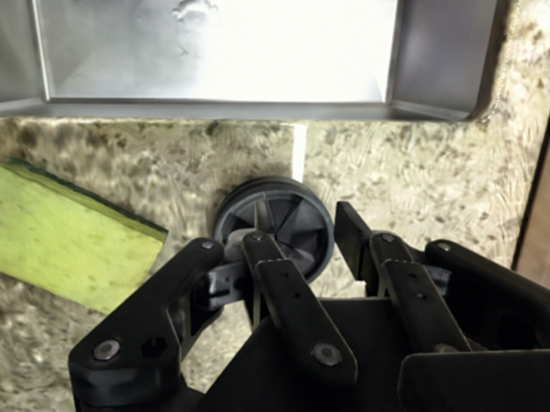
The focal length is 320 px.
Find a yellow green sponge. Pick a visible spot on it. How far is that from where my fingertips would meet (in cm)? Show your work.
Where the fingertips would meet: at (301, 217), depth: about 16.8 cm
Yellow green sponge: at (72, 243), depth: about 21.4 cm
Forward = object depth - fingertip depth = 21.4 - 16.8 = 4.6 cm
Right of the fingertips: about -14.5 cm
Down from the fingertips: about 2.6 cm
Distance = sqrt(forward^2 + right^2 + down^2) = sqrt(4.6^2 + (-14.5)^2 + 2.6^2) = 15.4 cm
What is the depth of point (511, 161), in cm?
23.8
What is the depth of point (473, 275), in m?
0.10
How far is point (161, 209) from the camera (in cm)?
23.2
